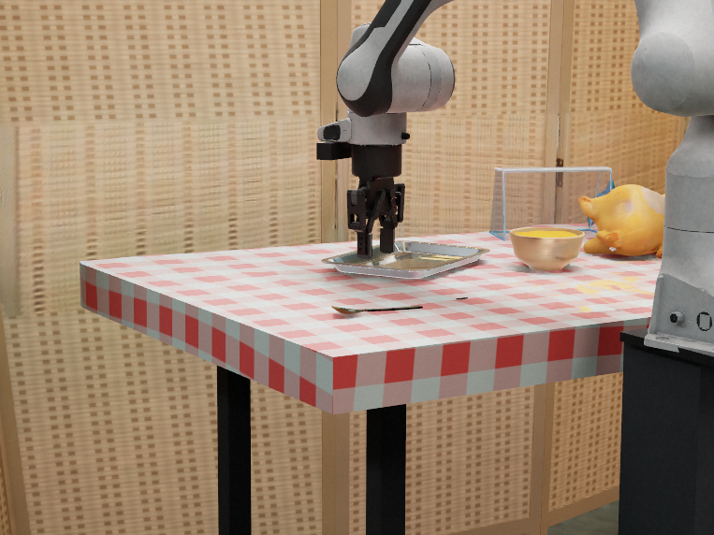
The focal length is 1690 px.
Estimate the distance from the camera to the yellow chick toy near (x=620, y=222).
That's 8.9 ft.
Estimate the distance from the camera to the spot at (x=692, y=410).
That's 6.7 ft.
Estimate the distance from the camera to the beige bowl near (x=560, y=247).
That's 8.5 ft.
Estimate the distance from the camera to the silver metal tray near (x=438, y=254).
That's 9.0 ft.
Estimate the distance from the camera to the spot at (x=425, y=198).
That's 10.5 ft.
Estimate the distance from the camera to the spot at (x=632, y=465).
That's 7.0 ft.
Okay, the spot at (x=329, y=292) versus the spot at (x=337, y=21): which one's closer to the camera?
The spot at (x=329, y=292), I think.
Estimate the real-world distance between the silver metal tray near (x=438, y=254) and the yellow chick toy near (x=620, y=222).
1.0 ft
